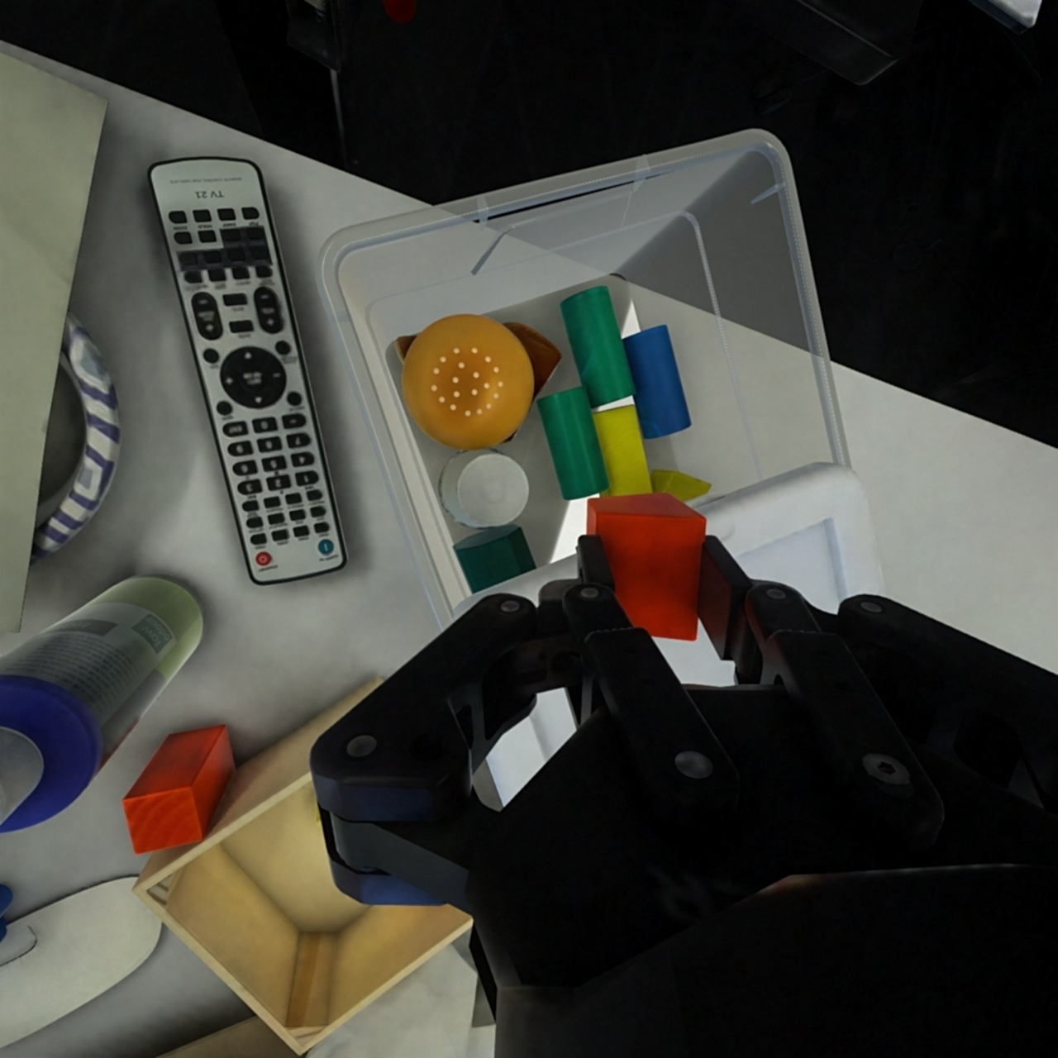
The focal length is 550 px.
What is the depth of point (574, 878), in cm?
6.5
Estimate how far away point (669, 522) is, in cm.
16.1
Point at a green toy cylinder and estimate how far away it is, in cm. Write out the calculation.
Location: (601, 381)
Edge pixels: (581, 291), (613, 401)
Apparent span = √((613 - 581)² + (401 - 291)²) = 115 px
Physical span ≈ 6.1 cm
Distance = focal length × physical span / apparent span = 550 × 6.1 / 115 = 29.2 cm
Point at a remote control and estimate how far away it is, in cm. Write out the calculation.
Location: (278, 541)
Edge pixels: (200, 156), (305, 578)
Apparent span = √((305 - 200)² + (578 - 156)²) = 435 px
Physical span ≈ 20.6 cm
Distance = focal length × physical span / apparent span = 550 × 20.6 / 435 = 26.0 cm
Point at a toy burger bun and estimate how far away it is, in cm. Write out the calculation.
Location: (481, 358)
Edge pixels: (467, 314), (467, 450)
Apparent span = 450 - 314 = 136 px
Physical span ≈ 7.1 cm
Distance = focal length × physical span / apparent span = 550 × 7.1 / 136 = 28.7 cm
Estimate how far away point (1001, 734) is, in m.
0.106
